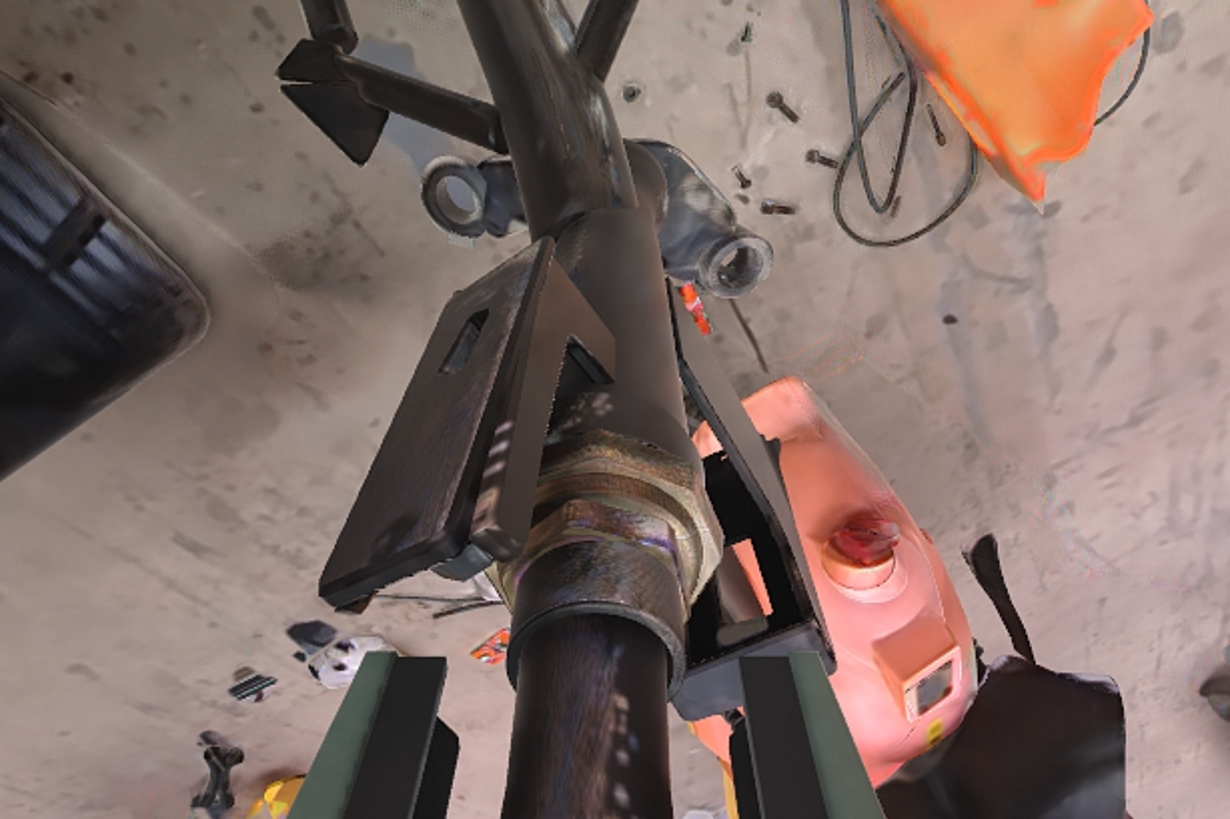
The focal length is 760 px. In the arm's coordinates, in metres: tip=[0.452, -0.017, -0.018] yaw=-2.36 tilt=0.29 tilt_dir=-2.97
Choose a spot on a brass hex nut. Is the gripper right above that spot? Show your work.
Brass hex nut: pixel (553, 531)
Where the gripper would land: (559, 550)
Error right in the picture ≈ -0.001 m
Error up in the picture ≈ 0.014 m
Picture right, in the arm's axes = (cos(yaw), sin(yaw)) = (cos(-2.36), sin(-2.36)) = (-0.710, -0.704)
Picture up, in the arm's axes = (-sin(yaw), cos(yaw)) = (0.704, -0.710)
Move = error right × picture right + error up × picture up = -0.001 × (-0.710, -0.704) + 0.014 × (0.704, -0.710) = (0.011, -0.009) m
Goal = tip + move = (0.452, -0.017) + (0.011, -0.009) = (0.463, -0.026) m
Length of the move = √(0.011² + (-0.009)²) = 0.014 m
Lined up (within 0.02 m)? 0.014 < 0.02, so yes
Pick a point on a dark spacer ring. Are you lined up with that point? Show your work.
Dark spacer ring: pixel (607, 589)
Where the gripper would land: (559, 550)
Error right in the picture ≈ 0.004 m
Error up in the picture ≈ 0.016 m (measured in the arm's xy plane; from this camera angle, the point appears below the landing spot)
Picture right, in the arm's axes = (cos(yaw), sin(yaw)) = (cos(-2.36), sin(-2.36)) = (-0.710, -0.704)
Picture up, in the arm's axes = (-sin(yaw), cos(yaw)) = (0.704, -0.710)
Move = error right × picture right + error up × picture up = 0.004 × (-0.710, -0.704) + 0.016 × (0.704, -0.710) = (0.008, -0.014) m
Goal = tip + move = (0.452, -0.017) + (0.008, -0.014) = (0.460, -0.031) m
Length of the move = √(0.008² + (-0.014)²) = 0.016 m
Lined up (within 0.02 m)? 0.016 < 0.02, so yes
